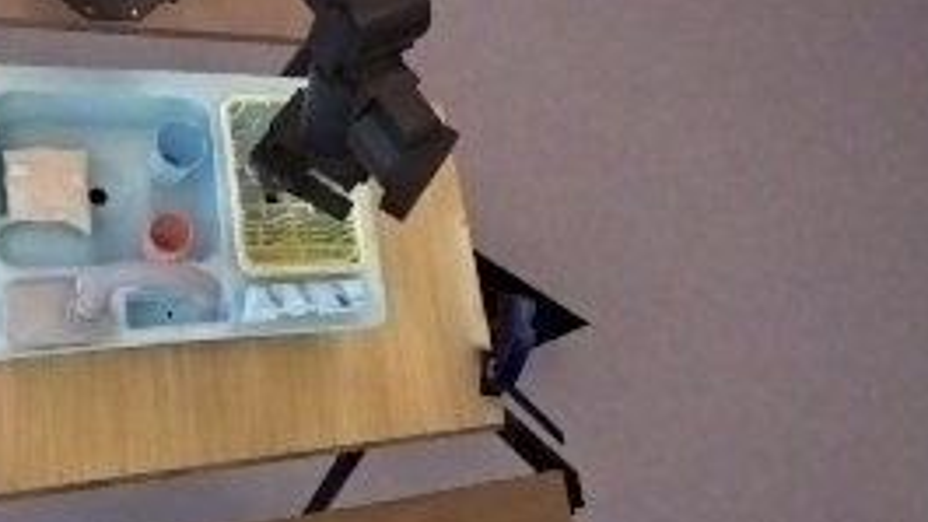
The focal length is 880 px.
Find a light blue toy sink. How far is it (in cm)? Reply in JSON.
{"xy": [64, 271], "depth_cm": 76.7}
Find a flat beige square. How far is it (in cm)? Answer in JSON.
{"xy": [40, 190], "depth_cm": 82.0}
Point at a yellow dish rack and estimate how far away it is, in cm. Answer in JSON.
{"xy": [285, 257], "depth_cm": 88.9}
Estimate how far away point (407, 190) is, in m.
0.723
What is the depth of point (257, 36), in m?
1.069
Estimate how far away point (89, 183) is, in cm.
86.1
